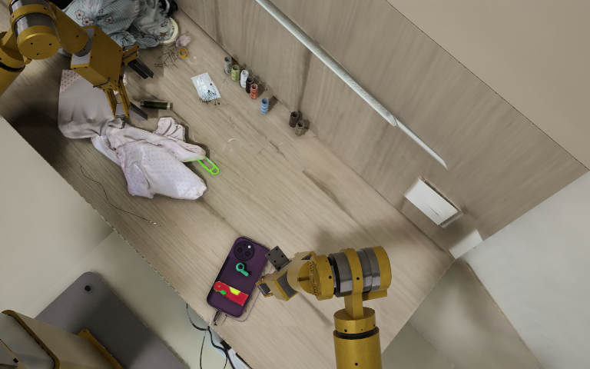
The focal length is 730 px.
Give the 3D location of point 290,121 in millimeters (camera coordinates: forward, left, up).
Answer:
(1516, 9, 133)

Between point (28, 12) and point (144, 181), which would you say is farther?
point (144, 181)

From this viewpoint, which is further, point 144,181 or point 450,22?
point 144,181

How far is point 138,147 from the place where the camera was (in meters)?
1.473

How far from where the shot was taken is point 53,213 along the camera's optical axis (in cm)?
222.8

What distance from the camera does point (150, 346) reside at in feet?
6.900

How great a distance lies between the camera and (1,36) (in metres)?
1.166

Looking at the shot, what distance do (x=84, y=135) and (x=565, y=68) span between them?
1008mm

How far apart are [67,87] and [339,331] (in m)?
0.848

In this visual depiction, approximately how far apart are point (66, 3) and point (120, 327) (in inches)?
39.11

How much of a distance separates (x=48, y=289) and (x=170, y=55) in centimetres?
95.5

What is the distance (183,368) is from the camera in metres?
2.092

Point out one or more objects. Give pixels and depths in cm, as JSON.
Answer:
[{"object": "dark green cylinder", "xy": [156, 105], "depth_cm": 152.9}, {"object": "white packet", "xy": [201, 88], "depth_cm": 155.7}, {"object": "pale dotted garment", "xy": [160, 147], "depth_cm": 146.9}, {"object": "purple phone", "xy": [246, 250], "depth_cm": 145.6}]

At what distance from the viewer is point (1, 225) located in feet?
7.238

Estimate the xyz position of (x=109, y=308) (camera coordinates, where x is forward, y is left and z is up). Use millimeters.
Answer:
(2125, 544, -364)

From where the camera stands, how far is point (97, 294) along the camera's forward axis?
7.000 ft

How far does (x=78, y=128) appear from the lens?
58.95 inches

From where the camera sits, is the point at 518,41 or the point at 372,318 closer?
the point at 518,41
